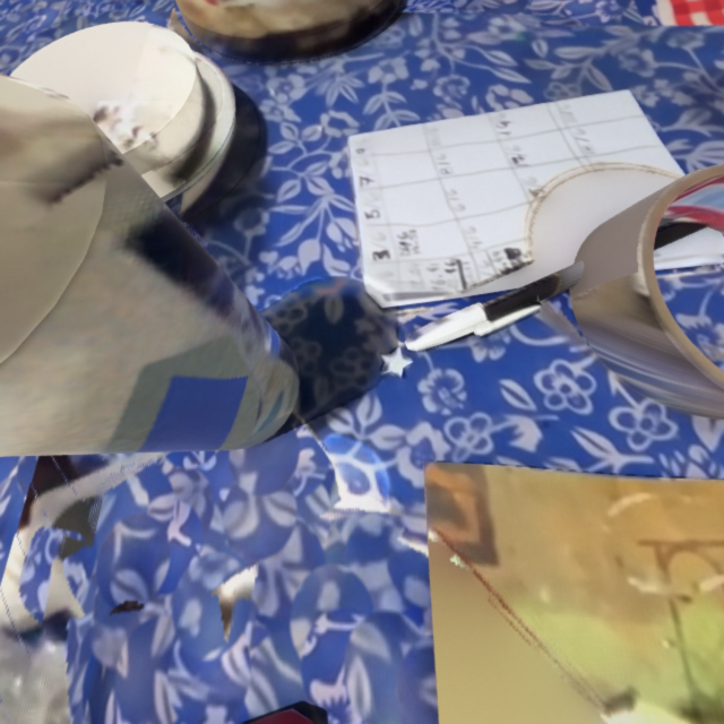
How far does the black pen at column 683, row 226 sit from the white paper sheet at column 572, row 154?
Answer:
It's about 2.4 inches.
For this image, determine the depth of the black pen at column 683, row 226.
Answer:
Looks like 4.8 inches.
Estimate depth: the white paper sheet at column 572, row 154.
Answer:
About 5.8 inches.
